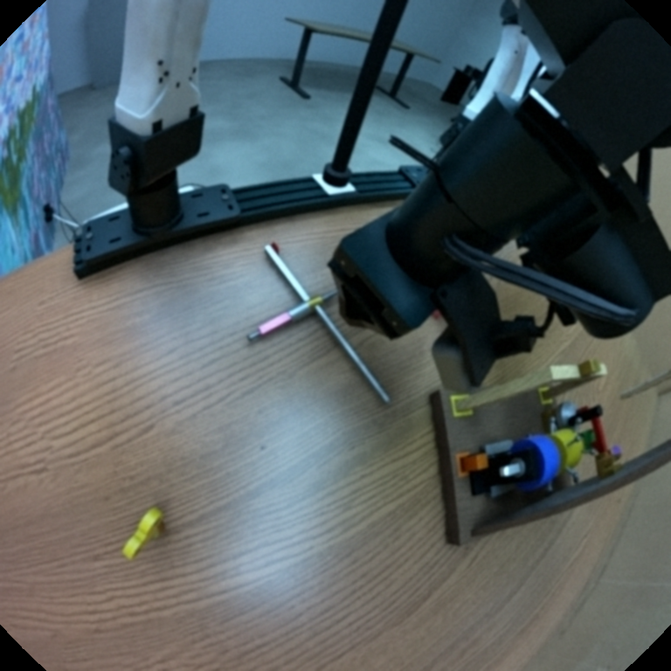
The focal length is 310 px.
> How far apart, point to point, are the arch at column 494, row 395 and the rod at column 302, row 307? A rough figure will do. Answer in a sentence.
The distance separating the arch at column 494, row 395 and the rod at column 302, row 307 is roughly 21 cm.
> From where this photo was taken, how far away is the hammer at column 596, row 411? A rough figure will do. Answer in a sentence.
From where the picture was taken, the hammer at column 596, row 411 is about 24 cm away.
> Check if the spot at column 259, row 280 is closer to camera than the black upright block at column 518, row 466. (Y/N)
N
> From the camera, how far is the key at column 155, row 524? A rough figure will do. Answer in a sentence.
The key at column 155, row 524 sits 17 cm from the camera.
